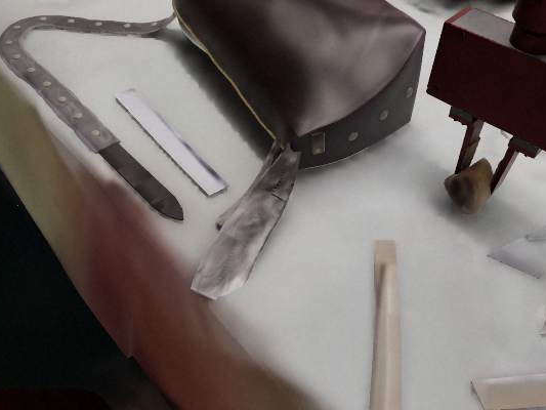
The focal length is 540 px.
Q1. camera to the long studded strap at pixel (12, 42) distance pls
A1. 73.8 centimeters

Q2. Judging from the image, how far is the short grey strap at pixel (236, 268) from the long studded strap at pixel (12, 42)?
A2. 49.1 centimeters

Q3. What's nearer the camera in this picture, the short grey strap at pixel (236, 268) or the tan strip at pixel (539, 396)?
A3. The tan strip

Q4. Depth estimate for the point at (515, 124), please.
A4. 46.8 centimeters

